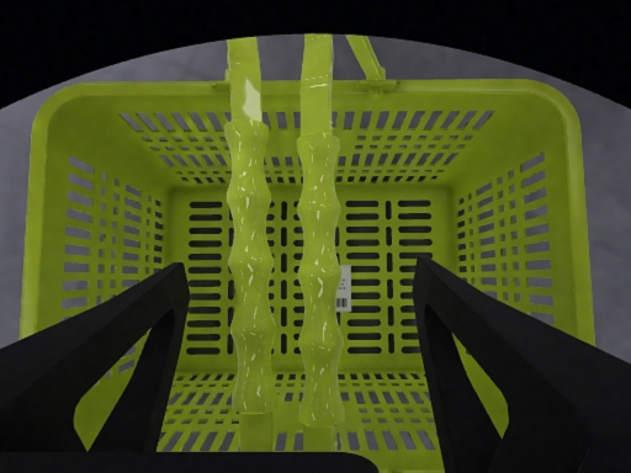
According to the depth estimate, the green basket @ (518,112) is twenty-nine centimetres from the camera.
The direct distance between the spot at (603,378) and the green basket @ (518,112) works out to twenty-seven centimetres.
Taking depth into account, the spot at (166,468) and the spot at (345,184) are forty centimetres apart.
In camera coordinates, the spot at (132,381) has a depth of eleven centimetres.
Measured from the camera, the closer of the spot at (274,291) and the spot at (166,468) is the spot at (166,468).
